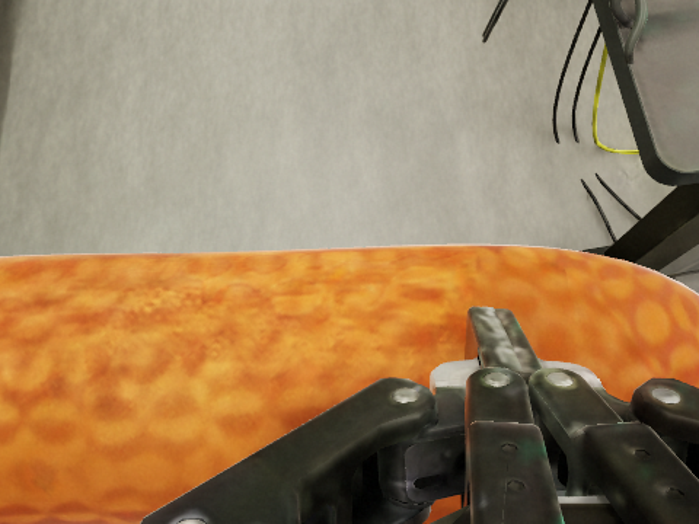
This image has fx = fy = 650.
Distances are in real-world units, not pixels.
I want to know how far point (517, 194) is from point (656, 366). Reply in plain English. I get 107.2 centimeters.
Compare the depth of point (632, 60) and point (656, 366). Which is farther? Reply in plain English. Point (632, 60) is the more distant one.
Pick the nearer of point (389, 179) and point (695, 67). Reply in plain English. Point (695, 67), by the look of it.
Tell me which of point (517, 358) and point (517, 194) is more distant from the lens. Reply in plain English. Point (517, 194) lies farther out.
Let me know the depth of point (109, 99). Reply in plain English. Depth: 129.4 centimeters.
